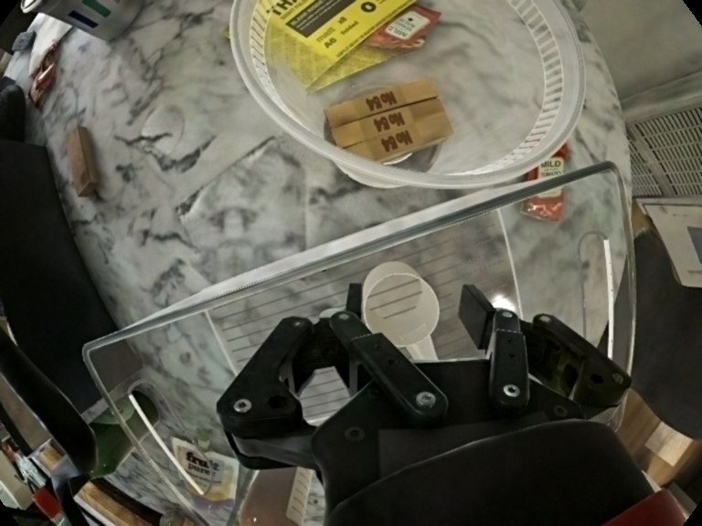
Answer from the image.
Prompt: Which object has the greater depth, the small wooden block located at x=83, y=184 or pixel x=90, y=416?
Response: Pixel x=90, y=416.

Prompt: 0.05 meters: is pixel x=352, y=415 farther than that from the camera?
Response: Yes.

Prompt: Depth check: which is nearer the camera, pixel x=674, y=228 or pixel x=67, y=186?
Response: Pixel x=67, y=186.

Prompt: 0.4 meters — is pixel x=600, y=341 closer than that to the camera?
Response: No.

